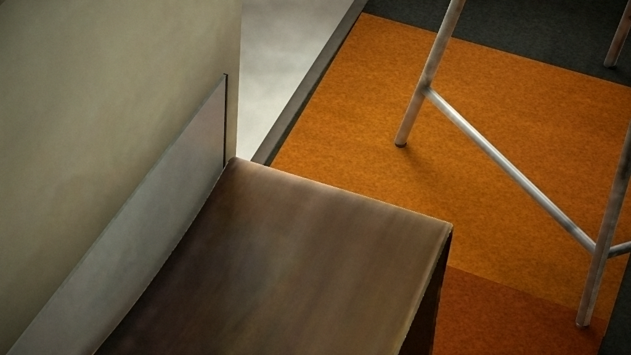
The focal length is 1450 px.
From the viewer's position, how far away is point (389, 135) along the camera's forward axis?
98.33 inches

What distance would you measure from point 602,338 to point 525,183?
260 mm

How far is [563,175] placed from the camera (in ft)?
8.049

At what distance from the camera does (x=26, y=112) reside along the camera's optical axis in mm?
1305

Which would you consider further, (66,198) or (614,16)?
(614,16)

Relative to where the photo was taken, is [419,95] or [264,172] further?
[419,95]

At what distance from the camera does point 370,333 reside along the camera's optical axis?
5.470 feet

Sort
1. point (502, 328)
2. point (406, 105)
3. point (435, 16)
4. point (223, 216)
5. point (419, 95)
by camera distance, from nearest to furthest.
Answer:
1. point (223, 216)
2. point (502, 328)
3. point (419, 95)
4. point (406, 105)
5. point (435, 16)

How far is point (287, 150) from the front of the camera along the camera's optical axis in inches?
96.45

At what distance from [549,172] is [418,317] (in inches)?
22.94

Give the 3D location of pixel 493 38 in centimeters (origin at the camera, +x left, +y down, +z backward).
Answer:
(-33.6, -26.2, -273.0)

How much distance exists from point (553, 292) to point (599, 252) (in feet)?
0.531

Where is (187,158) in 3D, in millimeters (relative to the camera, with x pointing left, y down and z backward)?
(152, -23, -1715)

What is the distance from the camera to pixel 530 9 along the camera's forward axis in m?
2.809

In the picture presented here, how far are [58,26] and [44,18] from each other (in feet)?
0.104

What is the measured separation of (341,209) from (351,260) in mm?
79

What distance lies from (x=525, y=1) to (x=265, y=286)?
1.299 metres

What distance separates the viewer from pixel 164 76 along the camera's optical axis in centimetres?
158.0

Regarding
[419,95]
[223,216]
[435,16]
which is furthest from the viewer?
[435,16]

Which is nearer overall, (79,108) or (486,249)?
(79,108)

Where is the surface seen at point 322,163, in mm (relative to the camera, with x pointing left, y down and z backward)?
(-12, -23, -2432)

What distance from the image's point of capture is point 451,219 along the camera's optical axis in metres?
2.354

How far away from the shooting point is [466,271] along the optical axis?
226.8 centimetres
